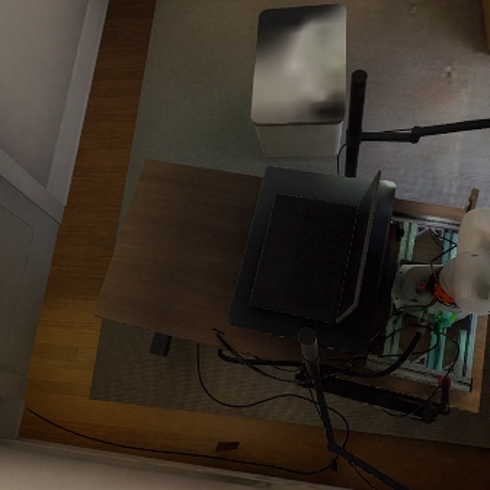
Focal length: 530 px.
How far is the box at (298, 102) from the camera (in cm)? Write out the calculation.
Real span ≈ 71.4 cm
Endpoints: (298, 7), (298, 156)
Span in pixels = 156 - 7 = 149 px
Depth = focal length · real span / span in pixels = 530 · 71.4 / 149 = 254.0 cm
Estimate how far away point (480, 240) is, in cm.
118.9
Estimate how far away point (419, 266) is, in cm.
151.8
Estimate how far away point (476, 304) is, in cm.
116.9
